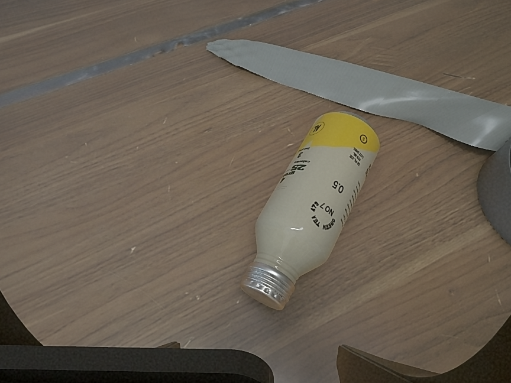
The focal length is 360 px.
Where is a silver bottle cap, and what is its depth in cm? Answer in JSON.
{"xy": [268, 280], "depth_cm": 25.8}
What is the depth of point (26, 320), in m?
0.289
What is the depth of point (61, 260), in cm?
31.3
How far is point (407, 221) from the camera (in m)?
0.341
